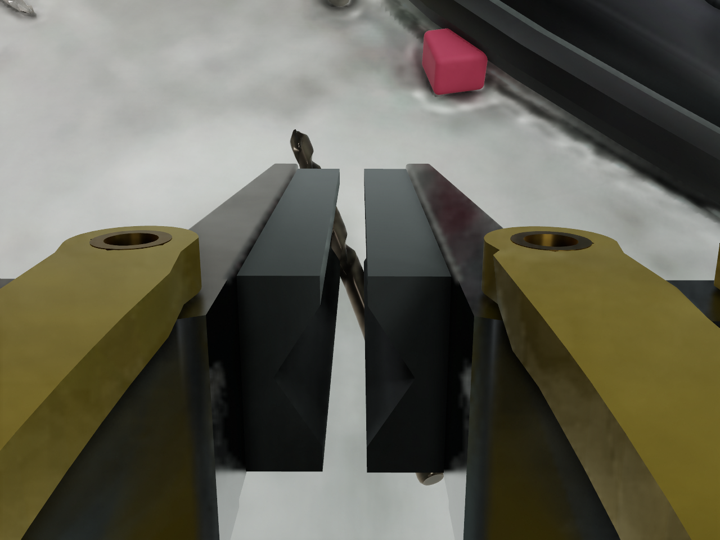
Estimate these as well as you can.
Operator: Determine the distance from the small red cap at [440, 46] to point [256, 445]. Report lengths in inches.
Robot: Estimated: 7.8in.
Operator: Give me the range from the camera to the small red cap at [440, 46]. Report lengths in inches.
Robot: It's 9.5in away.
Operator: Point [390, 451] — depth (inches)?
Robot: Roughly 2.7in from the viewpoint.
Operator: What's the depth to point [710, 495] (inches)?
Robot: The depth is 0.9in.
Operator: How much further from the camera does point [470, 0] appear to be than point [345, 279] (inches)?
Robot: It's 4.1in farther away.
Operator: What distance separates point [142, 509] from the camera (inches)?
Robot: Maybe 2.2in.
